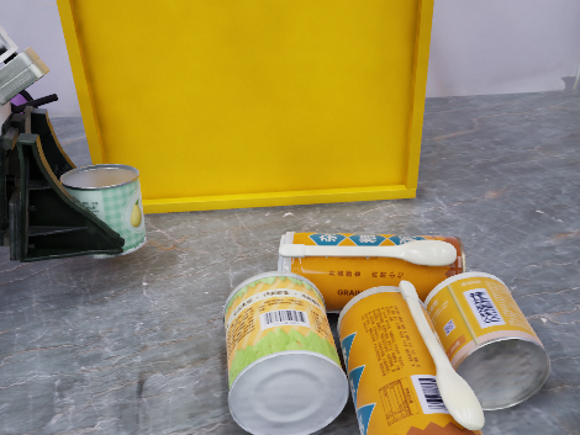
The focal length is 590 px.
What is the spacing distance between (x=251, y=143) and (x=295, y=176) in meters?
0.064

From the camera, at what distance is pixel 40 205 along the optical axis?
1.536ft

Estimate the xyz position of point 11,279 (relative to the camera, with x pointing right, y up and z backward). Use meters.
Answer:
(-0.265, -0.059, -0.554)

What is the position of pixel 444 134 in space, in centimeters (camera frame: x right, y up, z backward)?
(21.8, 11.6, -83.3)

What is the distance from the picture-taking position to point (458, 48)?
97.8 cm

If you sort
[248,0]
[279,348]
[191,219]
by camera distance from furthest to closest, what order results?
[191,219]
[248,0]
[279,348]

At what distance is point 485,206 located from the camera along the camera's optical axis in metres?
0.653

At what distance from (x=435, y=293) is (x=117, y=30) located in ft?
1.262

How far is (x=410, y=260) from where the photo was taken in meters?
0.451

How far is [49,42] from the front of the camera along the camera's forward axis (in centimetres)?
92.1

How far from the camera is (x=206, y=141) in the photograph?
0.629 meters

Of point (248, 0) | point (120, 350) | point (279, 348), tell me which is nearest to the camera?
point (279, 348)

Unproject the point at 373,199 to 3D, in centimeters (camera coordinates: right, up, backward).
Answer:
(9.4, 2.1, -66.6)

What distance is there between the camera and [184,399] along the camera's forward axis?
0.419 metres

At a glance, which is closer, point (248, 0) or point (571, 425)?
point (571, 425)

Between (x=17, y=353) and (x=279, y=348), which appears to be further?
(x=17, y=353)

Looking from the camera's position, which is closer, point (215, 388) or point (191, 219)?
point (215, 388)

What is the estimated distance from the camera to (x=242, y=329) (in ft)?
1.262

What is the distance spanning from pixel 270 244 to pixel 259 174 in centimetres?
9.6

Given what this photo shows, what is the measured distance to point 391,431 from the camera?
0.314 meters

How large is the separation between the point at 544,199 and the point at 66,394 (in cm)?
53.2

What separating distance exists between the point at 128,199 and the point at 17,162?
95 mm

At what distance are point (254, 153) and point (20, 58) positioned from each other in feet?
0.871
